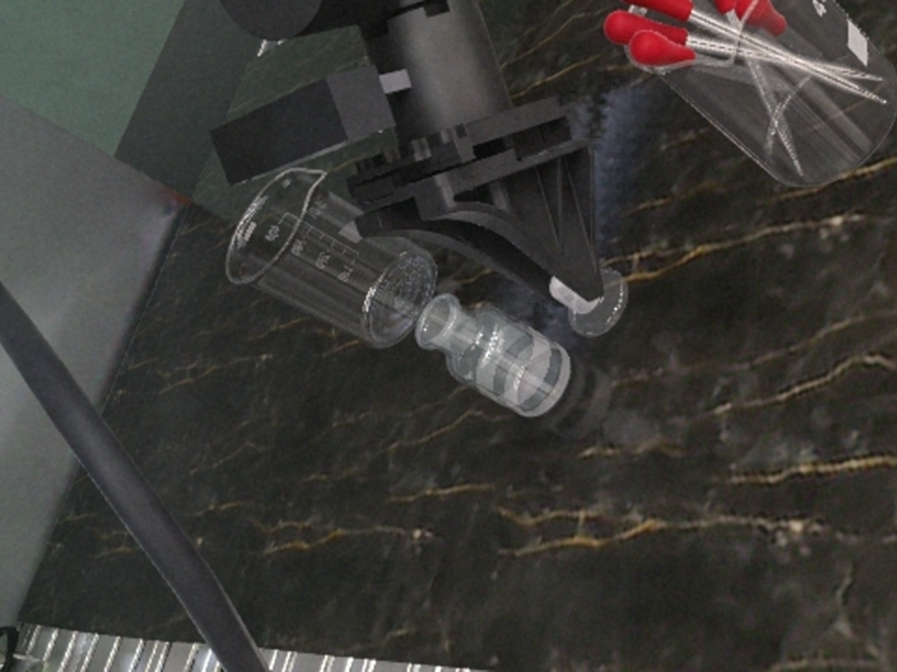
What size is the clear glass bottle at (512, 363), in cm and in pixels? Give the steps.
True span ≈ 8.6 cm
Endpoints: (422, 312), (562, 392)
Span in the image = √((562 − 422)² + (392 − 312)²) = 161 px
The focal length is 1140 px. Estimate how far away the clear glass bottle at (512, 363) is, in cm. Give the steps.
Depth = focal length × true span / span in the image = 1140 × 8.6 / 161 = 60.9 cm
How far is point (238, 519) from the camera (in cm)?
81.0
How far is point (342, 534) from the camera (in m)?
0.709
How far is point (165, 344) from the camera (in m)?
1.046
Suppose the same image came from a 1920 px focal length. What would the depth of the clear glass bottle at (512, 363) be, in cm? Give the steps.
Depth = focal length × true span / span in the image = 1920 × 8.6 / 161 = 102.6 cm
